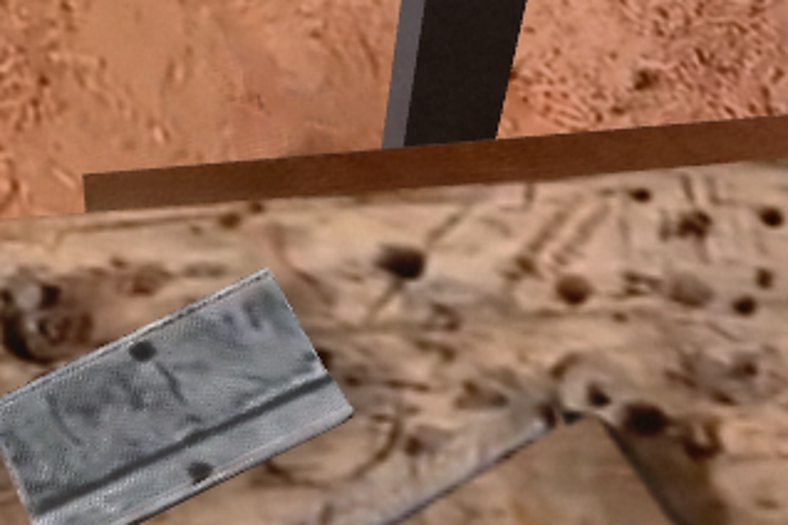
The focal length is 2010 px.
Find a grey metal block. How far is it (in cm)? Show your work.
Location: (157, 449)
Opposite edges: (15, 487), (309, 340)
Apparent size = sqrt((309 - 15)**2 + (487 - 340)**2) = 329 px
True size ~ 8.3 cm
Depth = focal length * true size / apparent size = 2010 * 8.3 / 329 = 50.7 cm
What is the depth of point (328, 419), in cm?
49.7
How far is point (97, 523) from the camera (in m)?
0.484
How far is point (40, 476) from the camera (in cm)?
49.1
